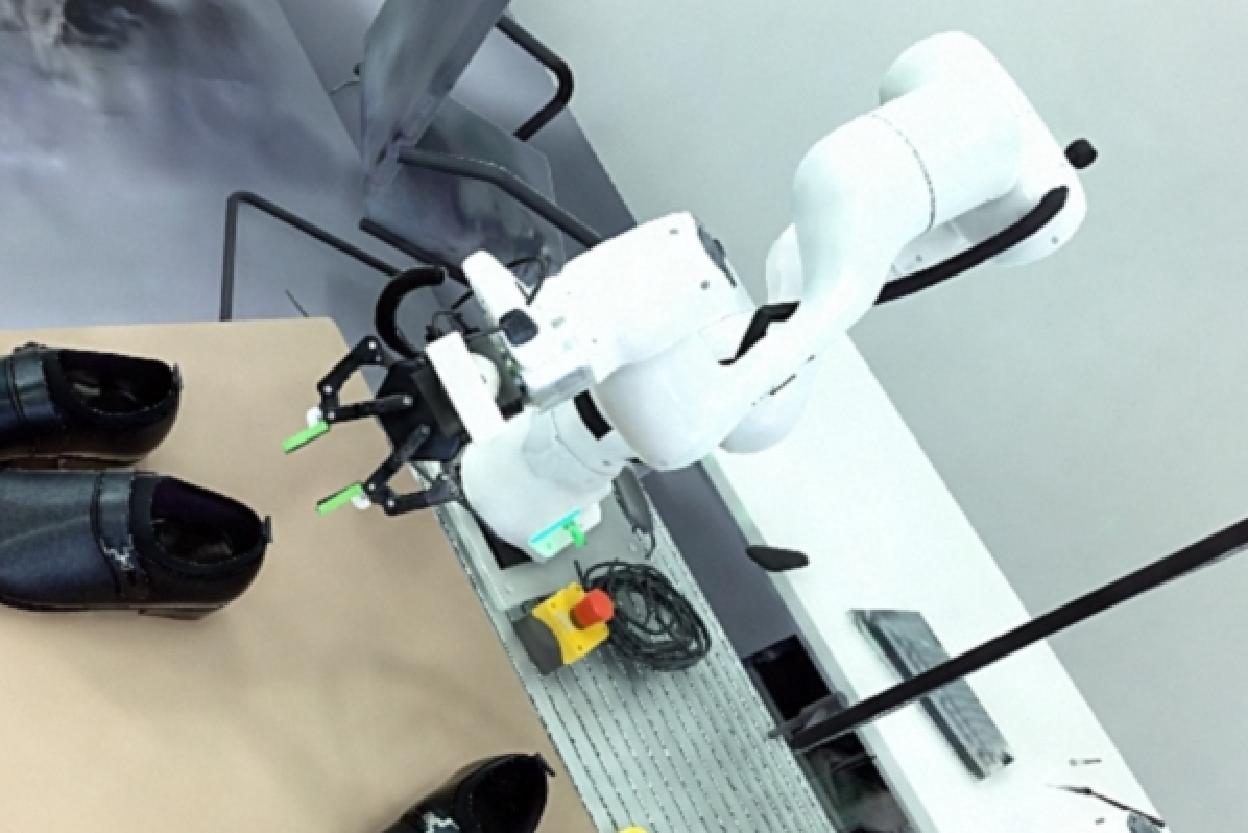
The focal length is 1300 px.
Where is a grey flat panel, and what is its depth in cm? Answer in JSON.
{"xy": [963, 735], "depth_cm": 179.2}
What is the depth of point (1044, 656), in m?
2.178
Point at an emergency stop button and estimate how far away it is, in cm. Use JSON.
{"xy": [562, 635], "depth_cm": 145.0}
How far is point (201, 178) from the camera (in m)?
2.817
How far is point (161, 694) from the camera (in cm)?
97.5
